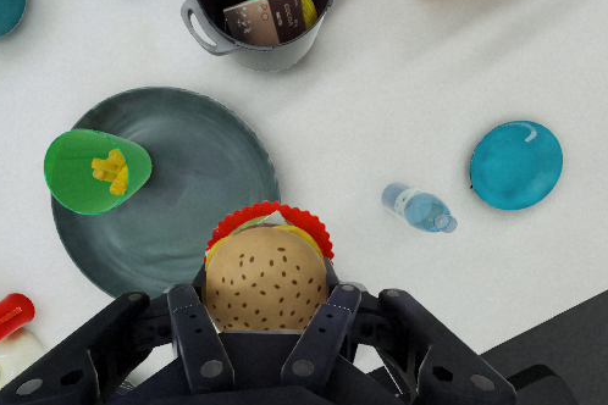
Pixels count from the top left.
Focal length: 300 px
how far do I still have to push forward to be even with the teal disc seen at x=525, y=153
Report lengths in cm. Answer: 16.0
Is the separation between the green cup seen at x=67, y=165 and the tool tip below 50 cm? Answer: Yep.
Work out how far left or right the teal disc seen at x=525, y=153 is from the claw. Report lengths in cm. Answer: 28.1 to the right
